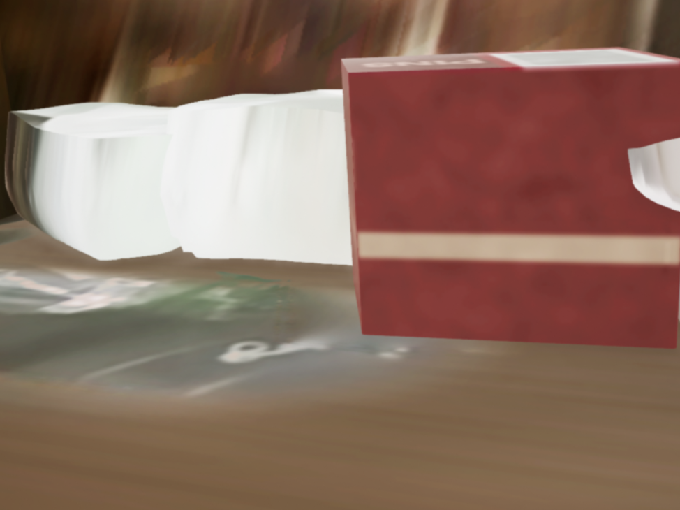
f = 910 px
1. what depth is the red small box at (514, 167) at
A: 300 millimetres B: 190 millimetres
B
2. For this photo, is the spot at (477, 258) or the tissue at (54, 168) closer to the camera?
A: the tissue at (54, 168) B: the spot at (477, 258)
B
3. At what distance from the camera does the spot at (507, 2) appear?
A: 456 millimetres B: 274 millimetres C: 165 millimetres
B
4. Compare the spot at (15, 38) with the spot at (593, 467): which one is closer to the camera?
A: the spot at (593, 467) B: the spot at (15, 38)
A
